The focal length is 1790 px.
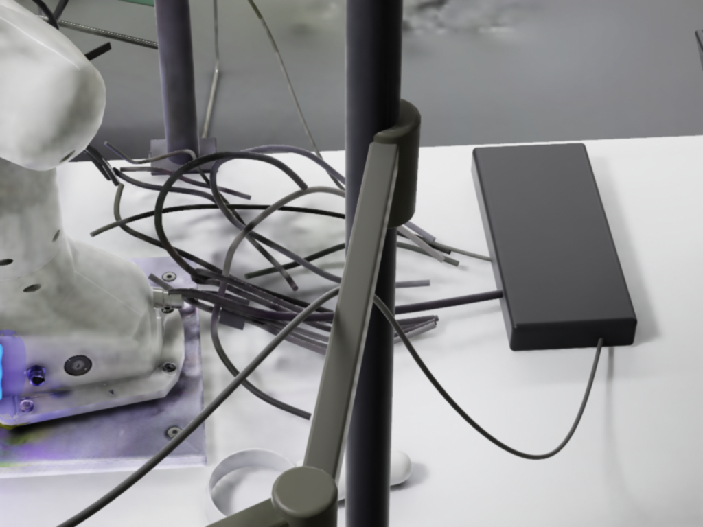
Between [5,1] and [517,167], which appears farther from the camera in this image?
[517,167]

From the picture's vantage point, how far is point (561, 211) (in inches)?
70.68

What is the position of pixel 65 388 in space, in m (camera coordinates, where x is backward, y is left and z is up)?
(-1.599, 0.255, -0.111)

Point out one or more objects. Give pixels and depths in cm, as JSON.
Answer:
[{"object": "white ring-shaped handle", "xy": [252, 458], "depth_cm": 156.8}]

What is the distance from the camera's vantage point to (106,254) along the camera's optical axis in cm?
162.1

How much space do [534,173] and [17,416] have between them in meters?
0.59

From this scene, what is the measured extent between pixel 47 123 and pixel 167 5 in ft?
1.43

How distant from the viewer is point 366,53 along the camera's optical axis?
1060 millimetres

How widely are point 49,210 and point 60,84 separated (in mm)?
191

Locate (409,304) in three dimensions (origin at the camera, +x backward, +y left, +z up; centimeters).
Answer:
(-169.2, -5.5, -3.9)

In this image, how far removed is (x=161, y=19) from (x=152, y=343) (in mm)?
347

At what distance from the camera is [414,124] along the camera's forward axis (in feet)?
3.63

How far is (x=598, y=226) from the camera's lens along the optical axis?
177.9 centimetres

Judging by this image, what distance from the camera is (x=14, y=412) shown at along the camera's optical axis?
157.8cm

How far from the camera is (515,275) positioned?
5.657 ft

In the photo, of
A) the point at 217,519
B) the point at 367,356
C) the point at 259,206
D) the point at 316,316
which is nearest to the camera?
the point at 367,356

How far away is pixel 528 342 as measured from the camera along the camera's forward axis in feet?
5.54

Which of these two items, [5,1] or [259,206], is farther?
[259,206]
